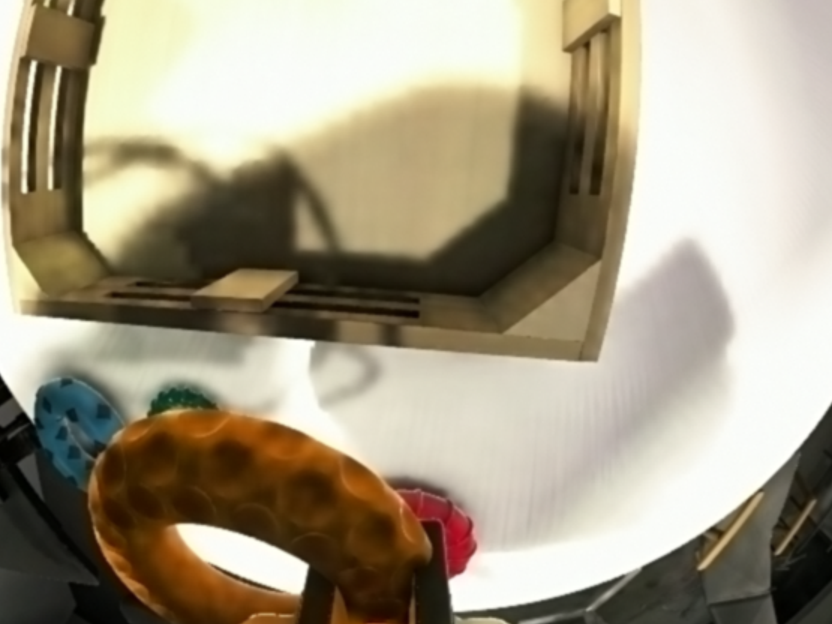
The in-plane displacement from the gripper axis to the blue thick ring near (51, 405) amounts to 8.8 in to the left and 1.0 in down.
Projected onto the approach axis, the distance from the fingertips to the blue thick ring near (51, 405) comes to 3.5 in.
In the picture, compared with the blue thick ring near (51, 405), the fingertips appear lower.
